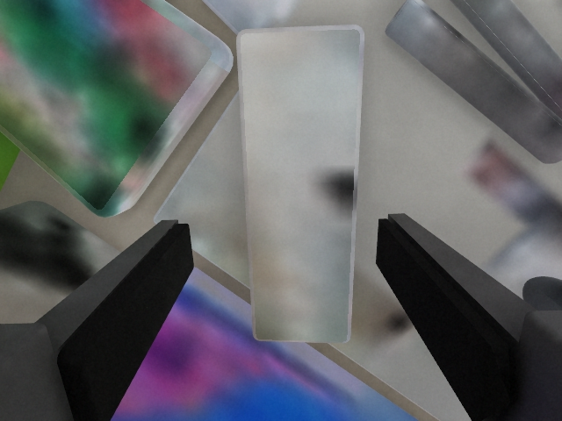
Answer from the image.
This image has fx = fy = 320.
In camera coordinates, the small white box seen at (284, 187) has a depth of 10.2 centimeters.
In camera coordinates, the spot at (463, 193) has a depth of 11.4 centimeters.
In camera coordinates, the spot at (161, 373) has a depth of 8.5 centimeters.
In camera coordinates, the spot at (93, 112) has a depth of 10.2 centimeters.
In camera coordinates, the spot at (494, 2) has a depth of 8.8 centimeters.
In camera coordinates, the spot at (414, 44) has a depth of 9.3 centimeters.
